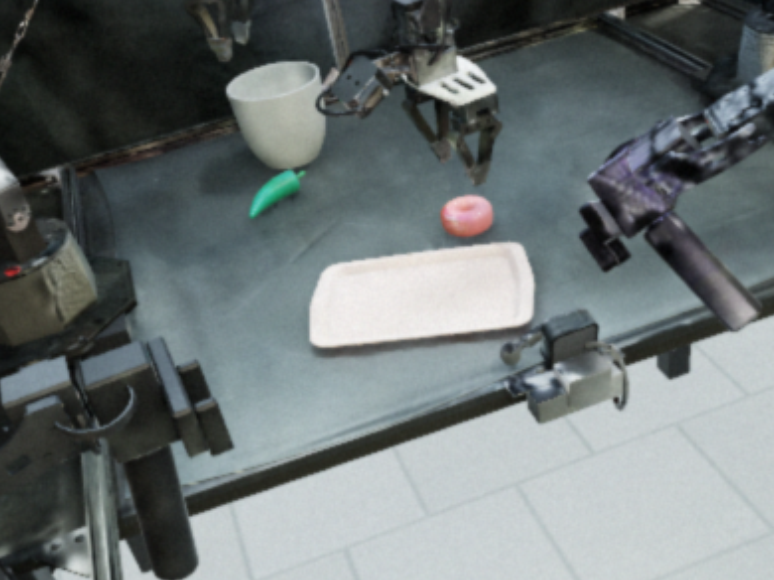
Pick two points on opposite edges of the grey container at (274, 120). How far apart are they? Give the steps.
Real span ≈ 15.0 cm
Edges: (269, 65), (290, 168)
Span in pixels = √((290 − 269)² + (168 − 65)²) = 105 px
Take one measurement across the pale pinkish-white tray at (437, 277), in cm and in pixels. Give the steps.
Real span ≈ 23.1 cm
Edges: (309, 307), (533, 282)
Span in pixels = √((533 − 309)² + (307 − 282)²) = 225 px
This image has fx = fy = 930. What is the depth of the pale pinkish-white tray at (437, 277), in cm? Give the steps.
Distance = focal length × real span ÷ span in pixels = 930 × 23.1 ÷ 225 = 95.5 cm
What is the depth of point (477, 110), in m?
0.89
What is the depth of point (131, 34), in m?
1.29
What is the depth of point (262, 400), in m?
0.88
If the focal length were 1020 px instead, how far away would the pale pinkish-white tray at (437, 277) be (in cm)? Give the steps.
Distance = focal length × real span ÷ span in pixels = 1020 × 23.1 ÷ 225 = 104.7 cm
